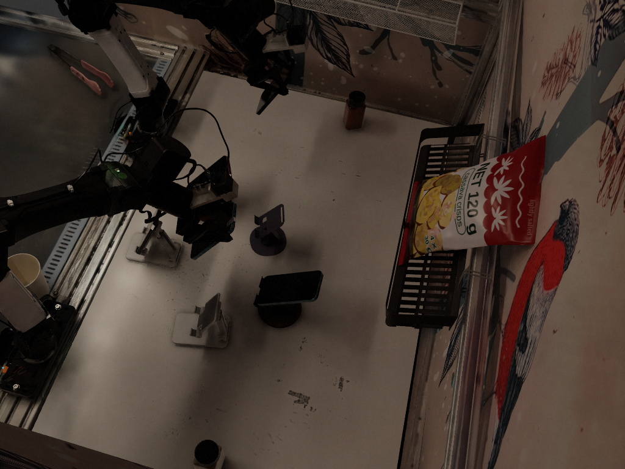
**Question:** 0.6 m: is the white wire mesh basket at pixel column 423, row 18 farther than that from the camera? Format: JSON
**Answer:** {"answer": true}

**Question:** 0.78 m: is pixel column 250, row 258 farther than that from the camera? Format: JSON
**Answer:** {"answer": true}

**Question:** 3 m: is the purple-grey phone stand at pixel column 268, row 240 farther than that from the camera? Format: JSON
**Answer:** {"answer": false}

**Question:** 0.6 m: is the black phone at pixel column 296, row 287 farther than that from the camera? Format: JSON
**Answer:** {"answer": true}

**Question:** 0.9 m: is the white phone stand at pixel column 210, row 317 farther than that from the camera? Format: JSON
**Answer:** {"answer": true}

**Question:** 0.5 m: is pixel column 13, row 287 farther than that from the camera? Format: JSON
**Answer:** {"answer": true}

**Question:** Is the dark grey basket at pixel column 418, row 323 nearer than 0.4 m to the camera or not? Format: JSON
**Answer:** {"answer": false}

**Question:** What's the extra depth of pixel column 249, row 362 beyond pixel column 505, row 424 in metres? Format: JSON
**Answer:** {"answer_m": 0.53}

